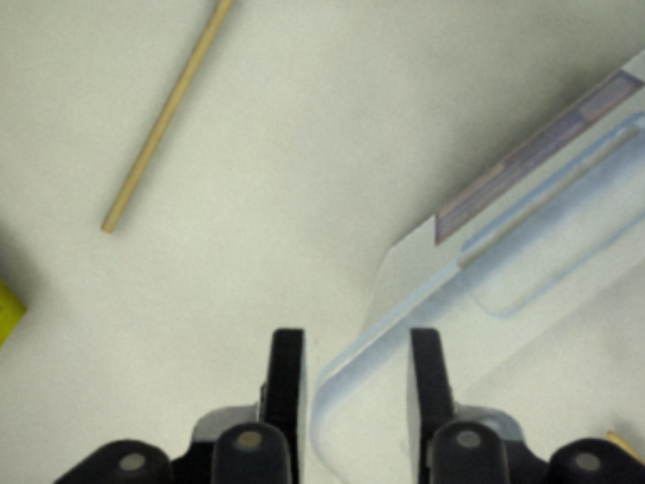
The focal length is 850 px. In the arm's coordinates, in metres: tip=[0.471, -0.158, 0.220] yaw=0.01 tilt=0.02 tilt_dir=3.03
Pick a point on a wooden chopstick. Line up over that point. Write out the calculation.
Wooden chopstick: at (116, 215)
Spot straight below the gripper: (358, 139)
Gap right in the image ~ -0.100 m
Gap up in the image ~ -0.032 m
Image right, in the arm's axes = (cos(yaw), sin(yaw)) = (cos(0.01), sin(0.01)) = (1.000, 0.010)
Image up, in the arm's axes = (-sin(yaw), cos(yaw)) = (-0.010, 1.000)
Move = gap right * image right + gap up * image up = -0.100 * (1.000, 0.010) + (-0.032) * (-0.010, 1.000) = (-0.100, -0.033) m
Target = tip + move = (0.471, -0.158) + (-0.100, -0.033) = (0.371, -0.191) m
Distance to move = sqrt((-0.100)**2 + (-0.033)**2) = 0.105 m
Lined up to begin with (within 0.02 m)? 0.105 >= 0.02, so no
